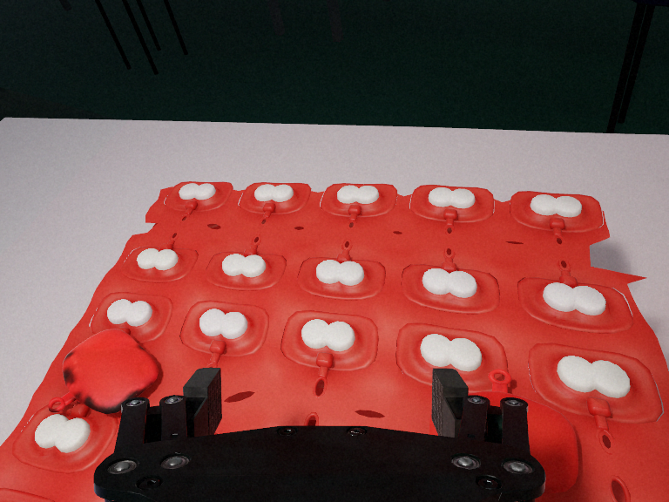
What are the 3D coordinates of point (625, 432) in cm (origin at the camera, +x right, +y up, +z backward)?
(11.3, -7.1, -19.8)

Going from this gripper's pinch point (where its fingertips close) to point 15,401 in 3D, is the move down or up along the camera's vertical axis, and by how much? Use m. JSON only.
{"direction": "down", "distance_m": 0.059}

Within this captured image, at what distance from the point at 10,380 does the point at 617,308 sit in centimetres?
40.6

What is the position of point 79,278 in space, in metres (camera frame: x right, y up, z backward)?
(-0.224, -0.024, -0.448)

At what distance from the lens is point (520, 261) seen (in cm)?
26.9

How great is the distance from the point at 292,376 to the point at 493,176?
11.53 inches

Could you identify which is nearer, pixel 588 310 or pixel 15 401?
pixel 588 310

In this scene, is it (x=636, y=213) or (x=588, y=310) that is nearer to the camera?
(x=588, y=310)

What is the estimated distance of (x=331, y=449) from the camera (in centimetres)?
11.0

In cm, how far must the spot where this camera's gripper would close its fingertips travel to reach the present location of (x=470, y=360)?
8.1

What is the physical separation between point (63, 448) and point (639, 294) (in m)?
0.350

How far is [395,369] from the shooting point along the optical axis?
230mm

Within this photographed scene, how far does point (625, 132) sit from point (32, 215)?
1817 mm

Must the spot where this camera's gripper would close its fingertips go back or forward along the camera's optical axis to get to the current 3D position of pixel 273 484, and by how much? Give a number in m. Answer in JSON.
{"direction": "back", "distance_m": 0.074}

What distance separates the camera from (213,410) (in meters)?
0.162

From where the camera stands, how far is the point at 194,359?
25.9 centimetres

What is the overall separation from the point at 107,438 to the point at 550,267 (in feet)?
0.757

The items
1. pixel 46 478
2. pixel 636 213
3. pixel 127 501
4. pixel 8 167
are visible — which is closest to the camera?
pixel 127 501

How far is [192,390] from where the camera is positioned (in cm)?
15.5

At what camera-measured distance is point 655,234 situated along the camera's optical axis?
375mm

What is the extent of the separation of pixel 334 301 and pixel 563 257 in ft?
0.399

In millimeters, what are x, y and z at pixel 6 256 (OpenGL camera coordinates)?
(-313, -5, -488)

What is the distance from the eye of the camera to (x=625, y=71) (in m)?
1.442

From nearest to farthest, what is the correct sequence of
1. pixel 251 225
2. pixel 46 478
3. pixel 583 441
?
pixel 583 441
pixel 46 478
pixel 251 225

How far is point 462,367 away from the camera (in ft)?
0.730

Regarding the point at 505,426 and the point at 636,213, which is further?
the point at 636,213

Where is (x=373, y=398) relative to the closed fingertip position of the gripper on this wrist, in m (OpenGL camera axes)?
(0.020, -0.016, -0.051)
